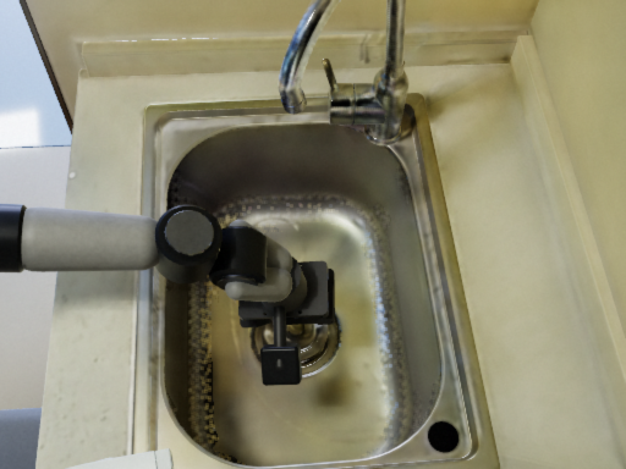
From where this photo was taken, how far away is the swivel spout at x=309, y=22?
=> The depth is 0.607 m.
what depth is the point at x=413, y=314 at
=> 0.906 m.
Estimate the real-world distance between the point at x=506, y=343 and the chrome tap at x=384, y=95.
=> They're about 0.307 m apart.
Quick sanity check: the point at x=484, y=21 more than 2 m out from the camera? True or false?
=> false
0.5 m — is the chrome tap at x=384, y=95 closer than that to the camera? True or false?
=> false
The point at x=509, y=38 is how far from the camera?
=> Estimated at 0.968 m.
How far from the point at x=484, y=21 is the point at x=270, y=58?
=> About 0.277 m apart.
Now find how far the swivel spout at x=309, y=22 is from the point at x=467, y=78.
=> Just about 0.432 m.
